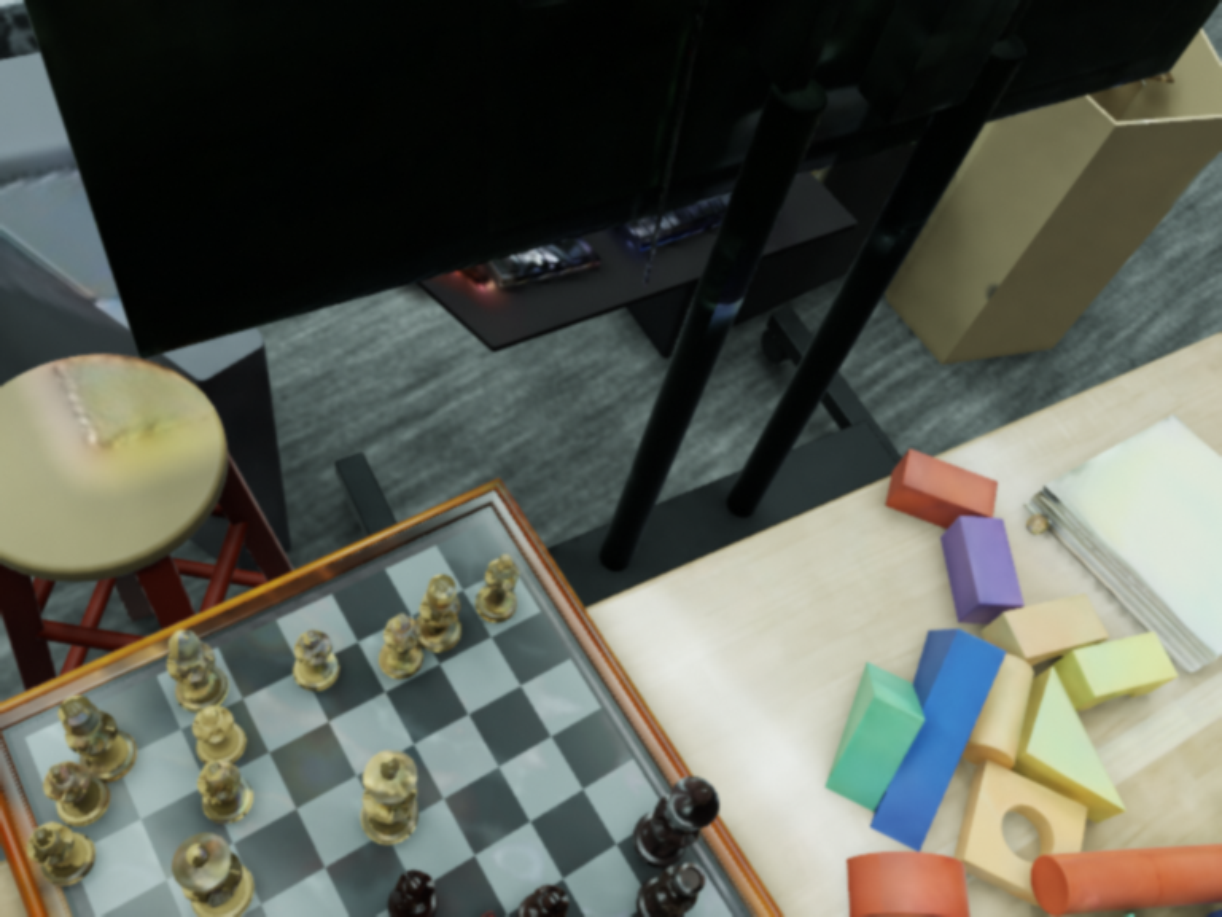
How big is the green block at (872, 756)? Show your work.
Actual size: about 9.9 cm
Opposite edges: (857, 803), (900, 676)
Size in the image = sqrt((900 - 857)^2 + (803 - 676)^2) = 134 px
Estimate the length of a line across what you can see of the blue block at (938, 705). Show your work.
Actual size: about 14.8 cm
Opposite edges: (883, 833), (970, 634)
Size in the image = sqrt((970 - 883)^2 + (833 - 634)^2) = 217 px
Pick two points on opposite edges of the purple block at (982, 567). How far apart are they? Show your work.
Actual size: about 5.0 cm
Opposite edges: (948, 576), (1013, 560)
Size in the image = sqrt((1013 - 948)^2 + (576 - 560)^2) = 67 px
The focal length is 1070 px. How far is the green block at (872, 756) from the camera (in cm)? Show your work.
Depth = focal length * actual size / size in the image = 1070 * 9.9 / 134 = 79.1 cm
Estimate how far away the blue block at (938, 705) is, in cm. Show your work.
Depth = focal length * actual size / size in the image = 1070 * 14.8 / 217 = 73.0 cm
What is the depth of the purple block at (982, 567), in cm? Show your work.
Depth = focal length * actual size / size in the image = 1070 * 5.0 / 67 = 79.9 cm
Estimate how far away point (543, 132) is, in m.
0.987
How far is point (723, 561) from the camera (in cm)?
81.6
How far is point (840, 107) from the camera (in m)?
1.188
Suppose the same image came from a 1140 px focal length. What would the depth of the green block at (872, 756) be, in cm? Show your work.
Depth = focal length * actual size / size in the image = 1140 * 9.9 / 134 = 84.2 cm
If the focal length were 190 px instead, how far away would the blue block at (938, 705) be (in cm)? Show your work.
Depth = focal length * actual size / size in the image = 190 * 14.8 / 217 = 13.0 cm
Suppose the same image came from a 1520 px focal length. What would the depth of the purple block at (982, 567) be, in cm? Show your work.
Depth = focal length * actual size / size in the image = 1520 * 5.0 / 67 = 113.4 cm
